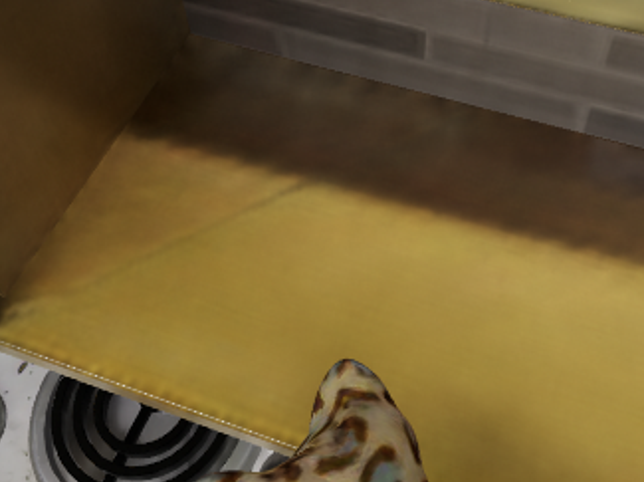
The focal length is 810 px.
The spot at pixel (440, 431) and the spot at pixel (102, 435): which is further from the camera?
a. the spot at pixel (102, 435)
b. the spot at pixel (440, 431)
a.
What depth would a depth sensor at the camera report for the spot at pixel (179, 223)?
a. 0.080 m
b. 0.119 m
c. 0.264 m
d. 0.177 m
c.
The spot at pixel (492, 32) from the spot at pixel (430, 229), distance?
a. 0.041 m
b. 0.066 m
b.
